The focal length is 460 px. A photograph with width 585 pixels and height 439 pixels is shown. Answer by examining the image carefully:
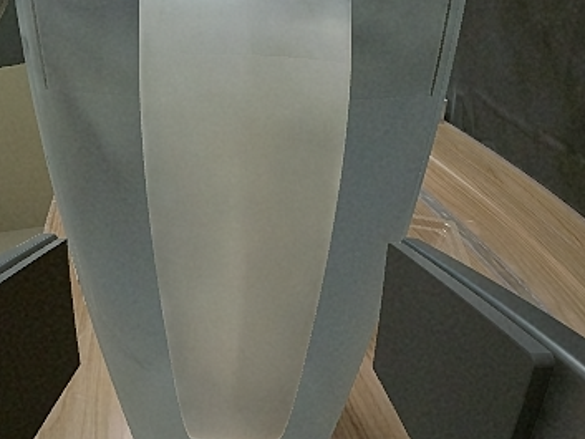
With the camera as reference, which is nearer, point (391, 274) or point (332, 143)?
point (332, 143)

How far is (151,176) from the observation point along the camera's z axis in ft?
0.217

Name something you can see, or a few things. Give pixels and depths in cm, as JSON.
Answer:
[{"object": "pitcher", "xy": [304, 121], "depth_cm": 6.5}]

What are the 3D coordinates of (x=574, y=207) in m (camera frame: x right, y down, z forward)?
(0.445, -0.033, 0.638)

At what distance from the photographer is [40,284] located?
69mm

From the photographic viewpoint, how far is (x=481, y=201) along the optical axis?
0.604 metres

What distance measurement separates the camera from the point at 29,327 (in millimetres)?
63

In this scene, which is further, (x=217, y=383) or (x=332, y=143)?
(x=217, y=383)

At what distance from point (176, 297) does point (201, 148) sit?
0.094ft

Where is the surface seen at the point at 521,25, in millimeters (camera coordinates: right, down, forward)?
(395, -341, 685)

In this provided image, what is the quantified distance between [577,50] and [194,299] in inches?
29.28

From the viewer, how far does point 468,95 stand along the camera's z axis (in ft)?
2.824

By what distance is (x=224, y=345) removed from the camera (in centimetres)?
8.5

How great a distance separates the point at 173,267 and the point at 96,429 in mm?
237

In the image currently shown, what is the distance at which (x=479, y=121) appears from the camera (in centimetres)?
84.0

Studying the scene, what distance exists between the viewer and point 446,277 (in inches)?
2.66

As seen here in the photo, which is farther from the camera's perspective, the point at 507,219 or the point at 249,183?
the point at 507,219
